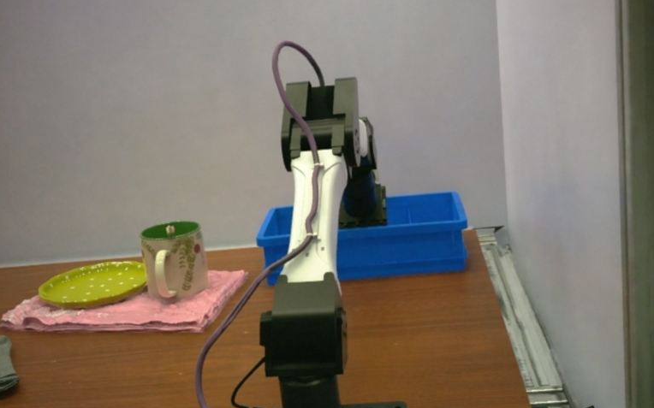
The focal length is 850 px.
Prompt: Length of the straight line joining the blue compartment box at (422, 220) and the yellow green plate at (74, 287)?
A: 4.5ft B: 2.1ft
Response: B

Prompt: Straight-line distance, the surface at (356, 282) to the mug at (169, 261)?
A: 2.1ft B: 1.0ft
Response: B

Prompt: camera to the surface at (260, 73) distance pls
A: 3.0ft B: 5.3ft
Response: B

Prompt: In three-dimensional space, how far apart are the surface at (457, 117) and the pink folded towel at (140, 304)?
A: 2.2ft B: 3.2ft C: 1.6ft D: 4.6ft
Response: A

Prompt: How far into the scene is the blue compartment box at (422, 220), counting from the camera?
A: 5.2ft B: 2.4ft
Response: A

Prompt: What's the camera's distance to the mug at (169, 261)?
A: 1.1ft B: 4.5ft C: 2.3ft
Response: B

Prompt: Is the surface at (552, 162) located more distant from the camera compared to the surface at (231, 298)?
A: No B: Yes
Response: A

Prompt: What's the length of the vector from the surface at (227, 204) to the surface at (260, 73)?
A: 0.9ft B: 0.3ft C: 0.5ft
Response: A

